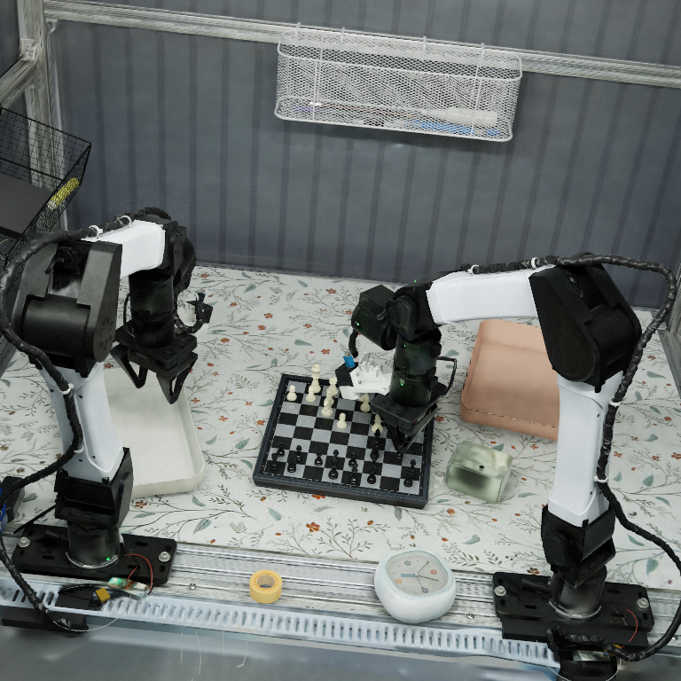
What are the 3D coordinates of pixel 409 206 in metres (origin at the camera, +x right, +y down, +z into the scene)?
(0.127, -0.249, 1.876)

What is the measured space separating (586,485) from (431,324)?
0.268 meters

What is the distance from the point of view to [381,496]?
1411 millimetres

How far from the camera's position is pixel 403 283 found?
6.408 ft

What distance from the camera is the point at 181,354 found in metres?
1.359

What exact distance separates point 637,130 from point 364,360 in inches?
24.40

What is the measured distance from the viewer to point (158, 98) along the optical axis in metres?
1.790

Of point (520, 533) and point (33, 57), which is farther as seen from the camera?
point (33, 57)

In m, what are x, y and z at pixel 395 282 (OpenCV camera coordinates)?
(0.105, -0.112, 1.953)

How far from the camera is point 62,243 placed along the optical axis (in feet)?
3.521

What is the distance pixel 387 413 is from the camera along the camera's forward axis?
4.440 ft

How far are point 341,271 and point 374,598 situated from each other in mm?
819

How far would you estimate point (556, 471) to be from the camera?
120.0 centimetres

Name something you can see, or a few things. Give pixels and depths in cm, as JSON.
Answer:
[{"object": "pale green box", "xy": [472, 477], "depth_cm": 143.4}, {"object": "yellow-orange tape roll", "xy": [256, 578], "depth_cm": 127.4}]

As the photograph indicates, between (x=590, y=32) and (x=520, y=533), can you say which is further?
(x=590, y=32)

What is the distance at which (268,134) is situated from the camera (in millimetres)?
1816

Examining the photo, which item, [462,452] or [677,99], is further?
[677,99]

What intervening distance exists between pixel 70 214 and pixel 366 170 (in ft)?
1.880
